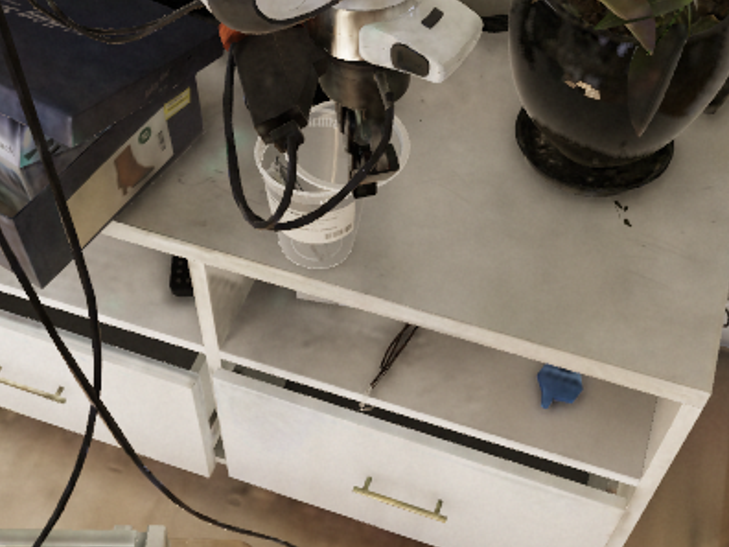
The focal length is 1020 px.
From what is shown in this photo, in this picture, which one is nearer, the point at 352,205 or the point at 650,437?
the point at 352,205

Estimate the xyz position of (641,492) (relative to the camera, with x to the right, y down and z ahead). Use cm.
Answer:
(32.0, 25.3, 117.1)

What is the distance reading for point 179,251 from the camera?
110.4 cm

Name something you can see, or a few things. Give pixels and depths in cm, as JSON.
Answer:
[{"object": "brown spectacles", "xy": [365, 400], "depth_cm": 117.3}, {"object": "plant", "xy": [641, 0], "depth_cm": 82.9}]

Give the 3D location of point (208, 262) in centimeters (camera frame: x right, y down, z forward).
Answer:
(-16.8, -1.2, 110.2)

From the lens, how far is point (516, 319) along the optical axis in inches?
40.73

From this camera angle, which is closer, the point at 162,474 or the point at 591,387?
the point at 591,387

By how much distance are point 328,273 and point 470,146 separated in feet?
0.805

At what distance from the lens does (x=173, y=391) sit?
128.4cm

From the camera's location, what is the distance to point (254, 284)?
130.9cm

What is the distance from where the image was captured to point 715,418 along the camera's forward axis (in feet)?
5.477

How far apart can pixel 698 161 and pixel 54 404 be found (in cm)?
92.2

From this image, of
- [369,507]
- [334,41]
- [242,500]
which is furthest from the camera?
[242,500]

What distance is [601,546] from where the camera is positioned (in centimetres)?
124.7

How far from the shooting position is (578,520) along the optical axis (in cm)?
121.5

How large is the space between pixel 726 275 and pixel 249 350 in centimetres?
55.7

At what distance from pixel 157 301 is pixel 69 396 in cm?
23.3

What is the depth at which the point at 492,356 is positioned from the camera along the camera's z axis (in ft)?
4.102
